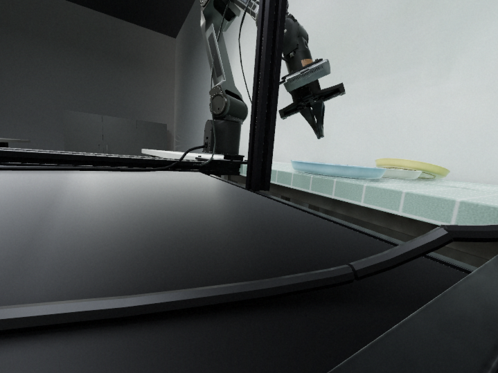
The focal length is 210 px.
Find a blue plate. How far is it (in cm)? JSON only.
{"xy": [316, 166], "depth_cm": 36.5}
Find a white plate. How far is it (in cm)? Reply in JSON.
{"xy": [395, 171], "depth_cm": 46.8}
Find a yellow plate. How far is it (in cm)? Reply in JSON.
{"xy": [411, 165], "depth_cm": 54.9}
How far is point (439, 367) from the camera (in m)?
0.028
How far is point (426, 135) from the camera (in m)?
0.739
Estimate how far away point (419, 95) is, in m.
0.754
